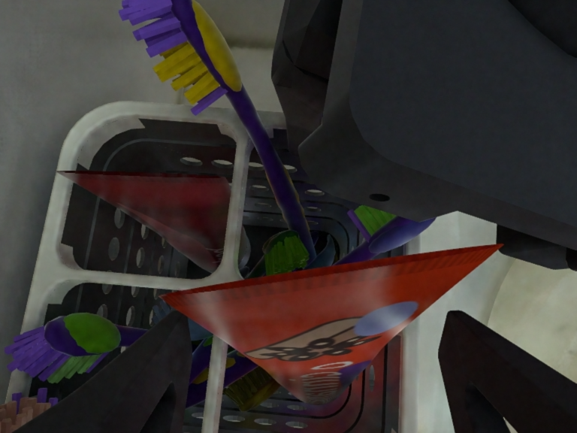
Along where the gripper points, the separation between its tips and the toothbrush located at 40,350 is 1.2 cm.
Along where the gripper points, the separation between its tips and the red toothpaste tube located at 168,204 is 5.4 cm.
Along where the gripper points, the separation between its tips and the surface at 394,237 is 2.8 cm.
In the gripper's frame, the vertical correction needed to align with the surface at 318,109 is 4.5 cm up.
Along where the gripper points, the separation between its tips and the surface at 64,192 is 4.9 cm.
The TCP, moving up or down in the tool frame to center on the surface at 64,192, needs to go 1.0 cm up.
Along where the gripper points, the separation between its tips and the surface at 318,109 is 1.7 cm.
